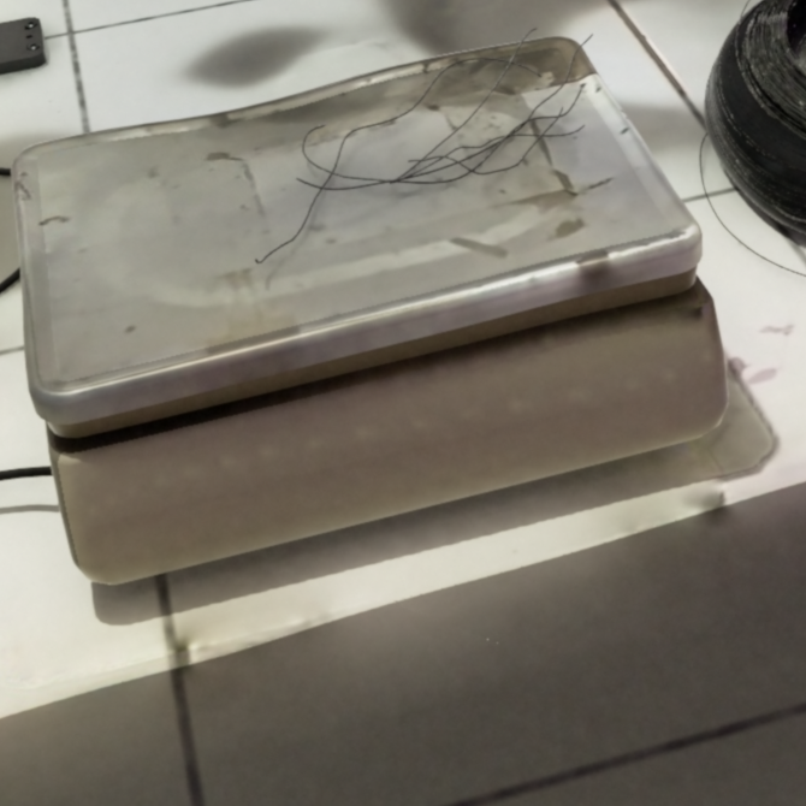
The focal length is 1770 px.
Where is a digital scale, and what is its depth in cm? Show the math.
Location: (543, 404)
Opposite edges: (59, 508), (723, 348)
Apparent size = sqrt((723 - 59)^2 + (508 - 348)^2) = 683 px
Physical size ≈ 33.4 cm
Distance from the camera = focal length * physical size / apparent size = 1770 * 33.4 / 683 = 86.6 cm
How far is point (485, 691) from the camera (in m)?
0.818
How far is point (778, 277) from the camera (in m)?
1.065
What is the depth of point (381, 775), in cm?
78.3
